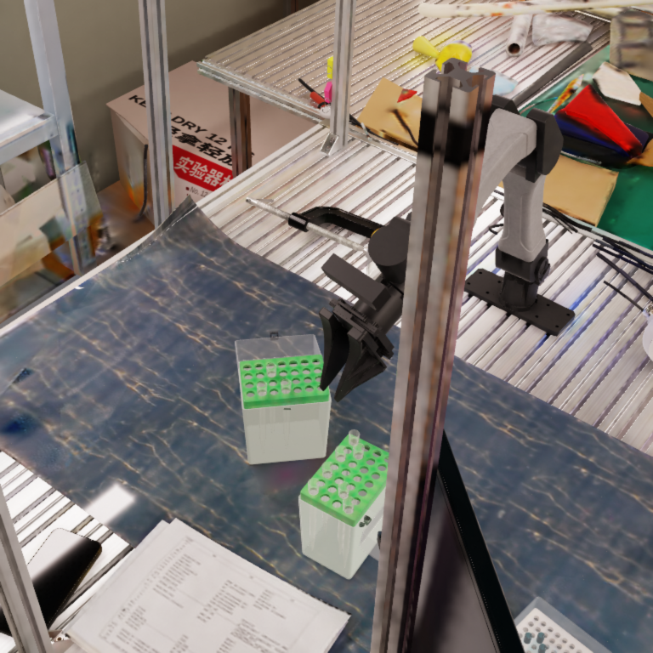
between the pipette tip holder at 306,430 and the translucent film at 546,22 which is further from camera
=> the translucent film
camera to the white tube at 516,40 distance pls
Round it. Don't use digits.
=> two hundred fifty centimetres
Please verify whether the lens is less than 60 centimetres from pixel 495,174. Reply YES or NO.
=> NO
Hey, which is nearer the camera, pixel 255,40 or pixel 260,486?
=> pixel 260,486
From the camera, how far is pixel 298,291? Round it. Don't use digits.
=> one hundred seventy-five centimetres
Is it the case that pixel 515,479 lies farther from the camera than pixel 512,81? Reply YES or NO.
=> NO
